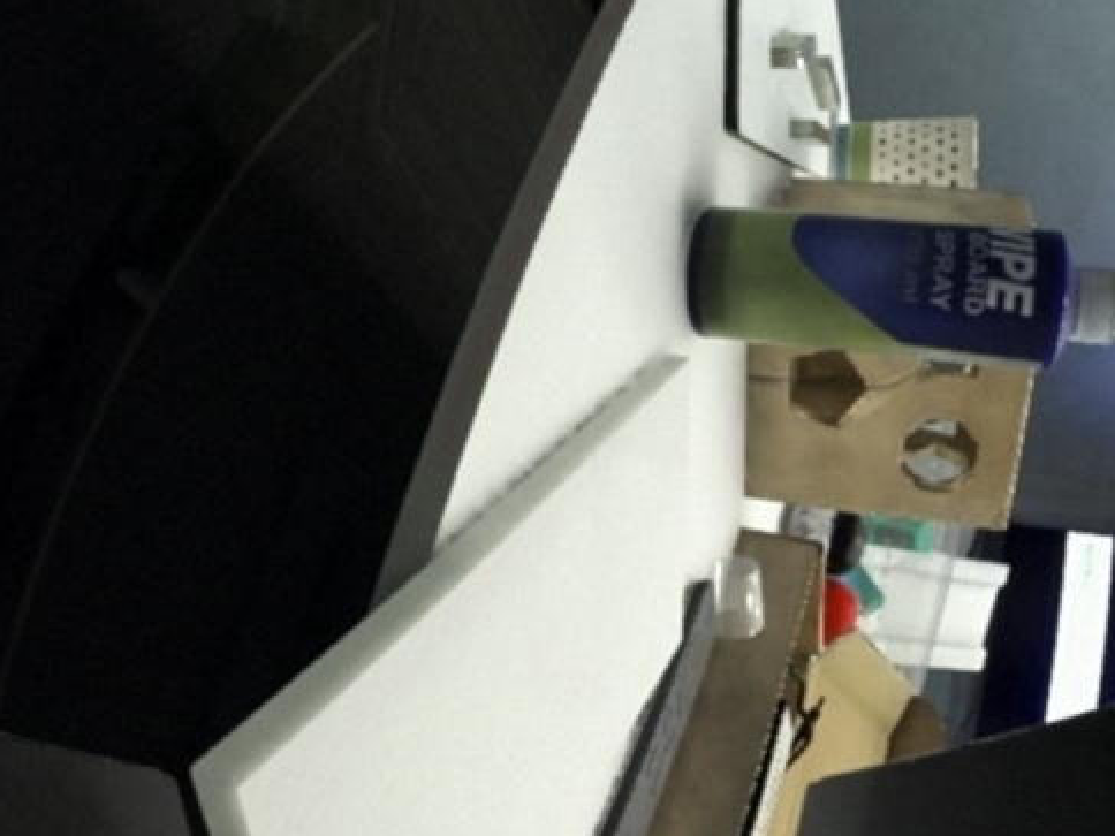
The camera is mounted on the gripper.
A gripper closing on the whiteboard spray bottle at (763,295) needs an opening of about 4.9 centimeters.
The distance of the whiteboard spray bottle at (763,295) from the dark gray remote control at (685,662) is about 15.5 centimeters.
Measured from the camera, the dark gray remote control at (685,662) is 36.8 centimeters away.
